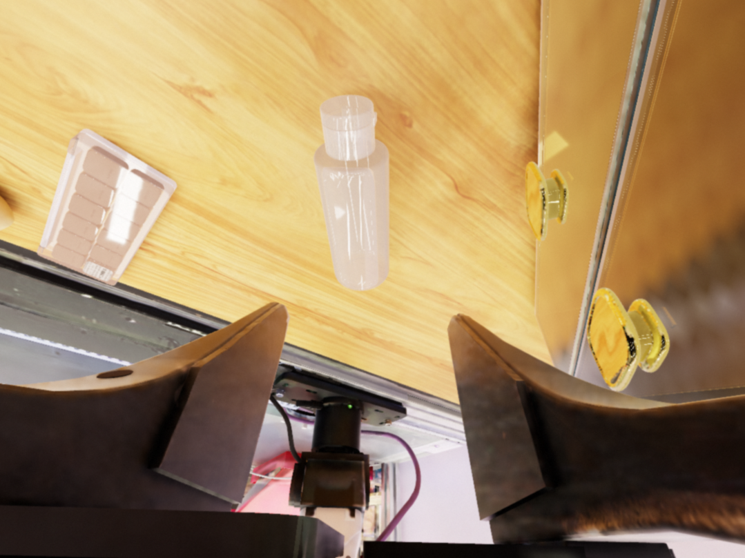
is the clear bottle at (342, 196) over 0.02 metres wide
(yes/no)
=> yes
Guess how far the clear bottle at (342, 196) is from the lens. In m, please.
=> 0.175 metres
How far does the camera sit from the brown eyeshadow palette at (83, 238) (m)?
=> 0.239 metres
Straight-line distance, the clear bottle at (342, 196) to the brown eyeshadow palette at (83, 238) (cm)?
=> 20.1 centimetres
